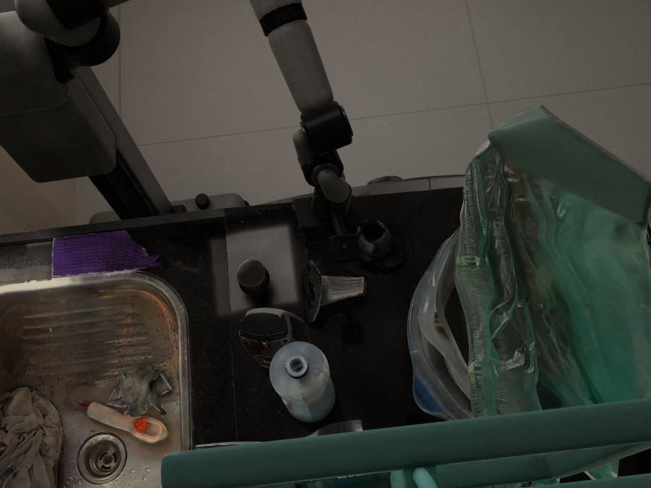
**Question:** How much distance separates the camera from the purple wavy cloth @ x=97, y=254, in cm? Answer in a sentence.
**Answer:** From where the picture was taken, the purple wavy cloth @ x=97, y=254 is about 142.9 cm away.

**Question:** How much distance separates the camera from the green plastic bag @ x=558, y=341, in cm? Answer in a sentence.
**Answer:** From where the picture was taken, the green plastic bag @ x=558, y=341 is about 90.9 cm away.

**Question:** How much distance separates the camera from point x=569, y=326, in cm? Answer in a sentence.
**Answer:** From where the picture was taken, point x=569, y=326 is about 90.7 cm away.

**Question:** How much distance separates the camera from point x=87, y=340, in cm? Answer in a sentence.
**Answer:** From where the picture was taken, point x=87, y=340 is about 149.8 cm away.

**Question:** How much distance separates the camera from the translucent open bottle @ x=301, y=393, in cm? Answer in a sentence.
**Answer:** From where the picture was taken, the translucent open bottle @ x=301, y=393 is about 108.8 cm away.

